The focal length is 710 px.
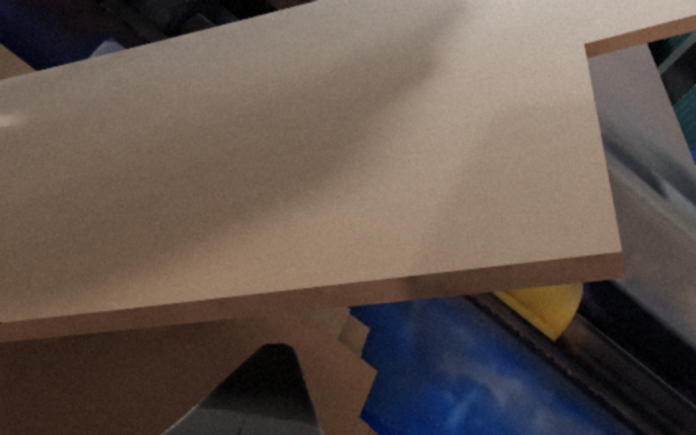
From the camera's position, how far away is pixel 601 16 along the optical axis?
0.468 ft

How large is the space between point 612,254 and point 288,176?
0.055 m

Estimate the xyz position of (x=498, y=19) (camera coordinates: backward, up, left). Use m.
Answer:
(-0.171, 0.048, -0.036)

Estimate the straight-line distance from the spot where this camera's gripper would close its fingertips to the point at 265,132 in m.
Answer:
0.049

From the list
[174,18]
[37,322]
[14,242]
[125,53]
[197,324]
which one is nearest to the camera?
[37,322]

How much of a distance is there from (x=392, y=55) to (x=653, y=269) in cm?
82.2

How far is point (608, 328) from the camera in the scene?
841mm

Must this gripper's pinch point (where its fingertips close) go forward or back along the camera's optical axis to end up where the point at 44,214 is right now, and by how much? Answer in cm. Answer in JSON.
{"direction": "forward", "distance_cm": 2.0}

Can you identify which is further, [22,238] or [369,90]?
[369,90]

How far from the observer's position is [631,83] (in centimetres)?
174.2

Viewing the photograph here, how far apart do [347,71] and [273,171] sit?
0.062 m

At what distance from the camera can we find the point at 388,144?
0.106 meters

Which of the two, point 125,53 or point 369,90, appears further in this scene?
point 125,53

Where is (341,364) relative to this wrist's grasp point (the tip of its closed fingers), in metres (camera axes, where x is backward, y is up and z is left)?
(-0.320, -0.065, -0.006)

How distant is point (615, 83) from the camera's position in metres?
1.615

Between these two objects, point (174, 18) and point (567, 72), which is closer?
point (567, 72)

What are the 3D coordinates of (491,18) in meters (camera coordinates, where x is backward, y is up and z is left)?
(-0.175, 0.049, -0.036)

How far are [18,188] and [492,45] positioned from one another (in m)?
0.103

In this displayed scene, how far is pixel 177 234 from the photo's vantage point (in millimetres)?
96

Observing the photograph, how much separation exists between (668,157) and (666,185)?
0.196m

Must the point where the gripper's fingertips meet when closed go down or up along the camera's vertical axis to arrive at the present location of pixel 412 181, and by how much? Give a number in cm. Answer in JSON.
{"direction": "up", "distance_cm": 2.8}

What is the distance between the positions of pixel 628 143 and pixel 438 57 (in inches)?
48.94

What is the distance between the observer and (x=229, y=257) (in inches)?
3.30

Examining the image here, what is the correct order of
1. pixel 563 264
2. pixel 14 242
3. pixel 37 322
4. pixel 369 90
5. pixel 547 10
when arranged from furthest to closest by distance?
pixel 547 10
pixel 369 90
pixel 14 242
pixel 37 322
pixel 563 264

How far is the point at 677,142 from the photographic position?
1.569m

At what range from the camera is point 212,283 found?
7.9 centimetres

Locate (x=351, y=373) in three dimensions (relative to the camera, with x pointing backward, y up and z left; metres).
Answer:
(-0.424, -0.093, -0.002)
